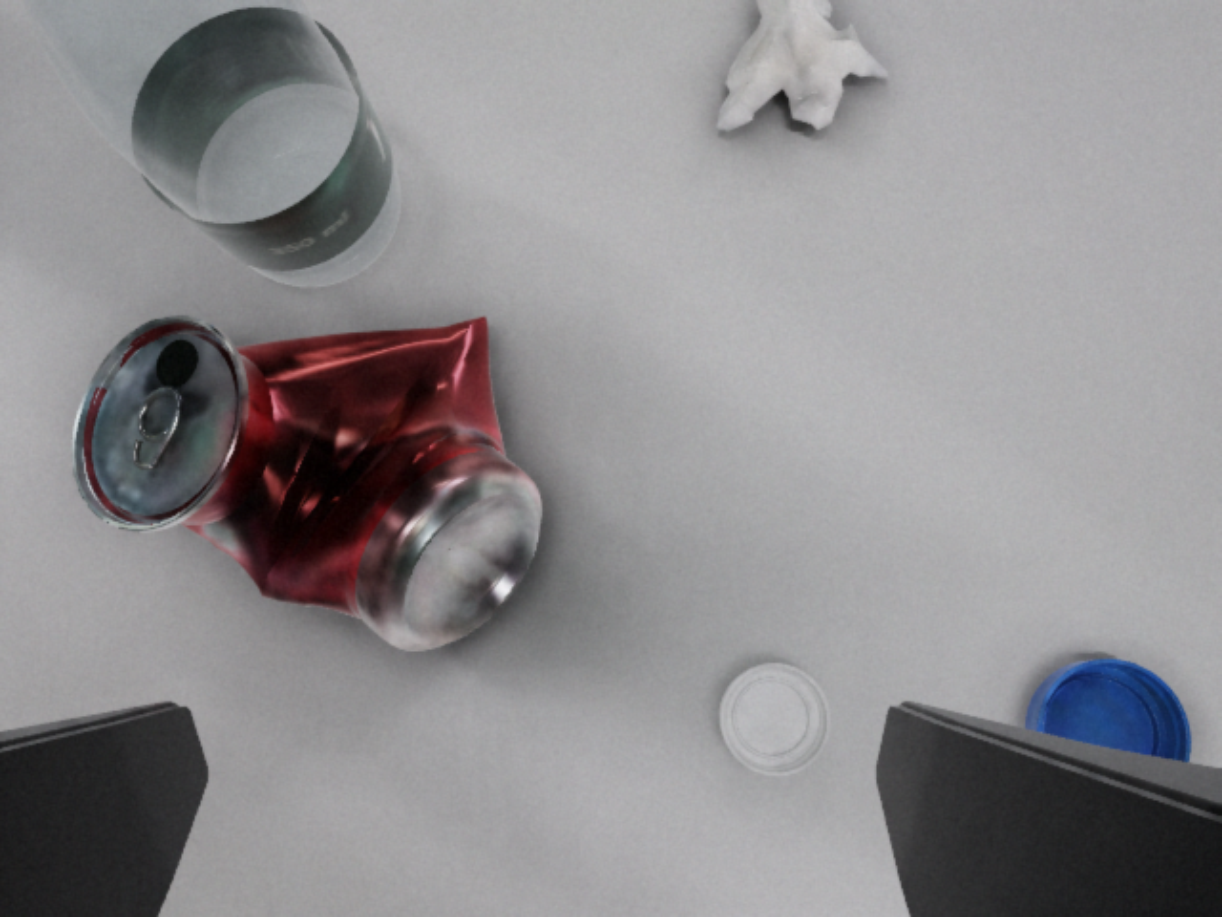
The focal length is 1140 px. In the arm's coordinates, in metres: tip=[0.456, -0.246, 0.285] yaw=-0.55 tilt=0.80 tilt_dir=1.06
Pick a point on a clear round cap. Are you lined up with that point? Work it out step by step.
Clear round cap: at (772, 721)
Where the gripper would land, going straight down: (607, 693)
Offset right in the image ≈ 0.047 m
Offset up in the image ≈ -0.008 m
Image right, in the arm's axes = (cos(yaw), sin(yaw)) = (cos(-0.55), sin(-0.55)) = (0.853, -0.523)
Image up, in the arm's axes = (-sin(yaw), cos(yaw)) = (0.523, 0.853)
Move = offset right × image right + offset up × image up = 0.047 × (0.853, -0.523) + (-0.008) × (0.523, 0.853) = (0.036, -0.031) m
New position = tip + move = (0.456, -0.246) + (0.036, -0.031) = (0.492, -0.277) m
Distance to move = √(0.036² + (-0.031)²) = 0.048 m
Lined up (within 0.02 m)? 0.048 ≥ 0.02, so no
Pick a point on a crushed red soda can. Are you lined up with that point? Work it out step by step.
Crushed red soda can: at (380, 434)
Where the gripper would land, going straight down: (607, 693)
Offset right in the image ≈ -0.062 m
Offset up in the image ≈ 0.070 m
Image right, in the arm's axes = (cos(yaw), sin(yaw)) = (cos(-0.55), sin(-0.55)) = (0.853, -0.523)
Image up, in the arm's axes = (-sin(yaw), cos(yaw)) = (0.523, 0.853)
Move = offset right × image right + offset up × image up = -0.062 × (0.853, -0.523) + 0.070 × (0.523, 0.853) = (-0.016, 0.092) m
New position = tip + move = (0.456, -0.246) + (-0.016, 0.092) = (0.440, -0.154) m
Distance to move = √((-0.016)² + 0.092²) = 0.093 m
Lined up (within 0.02 m)? 0.093 ≥ 0.02, so no
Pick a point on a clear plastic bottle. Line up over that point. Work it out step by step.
Clear plastic bottle: at (228, 94)
Where the gripper would land, going straight down: (607, 693)
Offset right in the image ≈ -0.071 m
Offset up in the image ≈ 0.118 m
Image right, in the arm's axes = (cos(yaw), sin(yaw)) = (cos(-0.55), sin(-0.55)) = (0.853, -0.523)
Image up, in the arm's axes = (-sin(yaw), cos(yaw)) = (0.523, 0.853)
Move = offset right × image right + offset up × image up = -0.071 × (0.853, -0.523) + 0.118 × (0.523, 0.853) = (0.001, 0.138) m
New position = tip + move = (0.456, -0.246) + (0.001, 0.138) = (0.457, -0.108) m
Distance to move = √(0.001² + 0.138²) = 0.138 m
Lined up before moving (within 0.02 m)? 0.138 ≥ 0.02, so no
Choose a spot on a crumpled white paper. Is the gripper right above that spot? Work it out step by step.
Crumpled white paper: at (810, 88)
Where the gripper would land, going straight down: (607, 693)
Offset right in the image ≈ 0.060 m
Offset up in the image ≈ 0.178 m
Image right, in the arm's axes = (cos(yaw), sin(yaw)) = (cos(-0.55), sin(-0.55)) = (0.853, -0.523)
Image up, in the arm's axes = (-sin(yaw), cos(yaw)) = (0.523, 0.853)
Move = offset right × image right + offset up × image up = 0.060 × (0.853, -0.523) + 0.178 × (0.523, 0.853) = (0.144, 0.120) m
New position = tip + move = (0.456, -0.246) + (0.144, 0.120) = (0.600, -0.126) m
Distance to move = √(0.144² + 0.120²) = 0.187 m
Lined up (within 0.02 m)? 0.187 ≥ 0.02, so no
